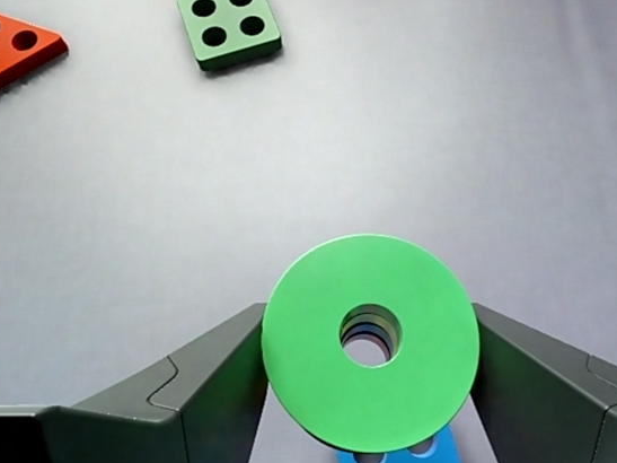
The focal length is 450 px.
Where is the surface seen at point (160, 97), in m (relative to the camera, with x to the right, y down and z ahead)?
(-0.073, -0.066, 0.238)

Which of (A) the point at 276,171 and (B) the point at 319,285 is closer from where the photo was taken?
(B) the point at 319,285

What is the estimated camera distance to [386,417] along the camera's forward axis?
0.083 metres

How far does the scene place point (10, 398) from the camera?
0.616 feet

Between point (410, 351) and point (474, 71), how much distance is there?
0.627 feet

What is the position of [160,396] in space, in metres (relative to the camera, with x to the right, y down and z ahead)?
(-0.019, 0.022, 0.060)

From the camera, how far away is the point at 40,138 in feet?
0.764

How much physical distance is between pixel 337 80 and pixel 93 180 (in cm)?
12.8

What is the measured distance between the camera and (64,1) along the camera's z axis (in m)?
0.264

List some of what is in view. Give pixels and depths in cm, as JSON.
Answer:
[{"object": "green ring", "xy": [357, 409], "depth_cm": 8.4}, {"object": "green square", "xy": [223, 0], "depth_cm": 24.7}]

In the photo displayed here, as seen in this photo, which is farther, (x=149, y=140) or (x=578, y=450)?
(x=149, y=140)

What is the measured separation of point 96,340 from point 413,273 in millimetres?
154

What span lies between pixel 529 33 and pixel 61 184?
0.249 metres

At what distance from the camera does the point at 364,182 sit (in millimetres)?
213

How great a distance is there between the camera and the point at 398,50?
0.788 ft

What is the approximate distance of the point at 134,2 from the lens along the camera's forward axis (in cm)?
26.1

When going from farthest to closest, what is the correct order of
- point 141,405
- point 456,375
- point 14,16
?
point 14,16 > point 456,375 > point 141,405

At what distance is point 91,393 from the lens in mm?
186
